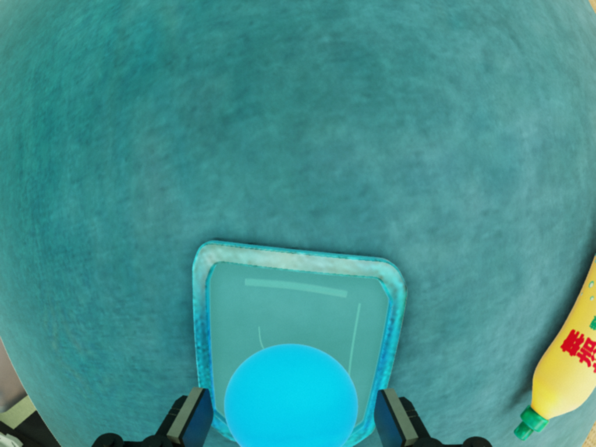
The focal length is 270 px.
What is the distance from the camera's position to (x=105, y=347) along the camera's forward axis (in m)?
0.147

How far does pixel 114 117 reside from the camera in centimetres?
13.5

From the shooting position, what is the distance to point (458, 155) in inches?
5.38

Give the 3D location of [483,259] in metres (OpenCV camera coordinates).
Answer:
(0.114, 0.022, 0.141)

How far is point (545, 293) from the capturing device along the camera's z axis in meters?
0.144

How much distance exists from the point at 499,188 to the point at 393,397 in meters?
0.135

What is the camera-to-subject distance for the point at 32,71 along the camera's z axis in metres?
0.130

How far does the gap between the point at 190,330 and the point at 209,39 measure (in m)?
0.173

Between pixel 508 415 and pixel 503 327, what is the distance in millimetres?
114

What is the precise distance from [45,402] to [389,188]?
37.6 cm

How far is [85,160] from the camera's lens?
13.7cm

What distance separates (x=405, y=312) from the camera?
14.4cm

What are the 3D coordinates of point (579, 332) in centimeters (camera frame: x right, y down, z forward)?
(20.8, 8.0, 11.4)

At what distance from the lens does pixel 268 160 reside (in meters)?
0.137
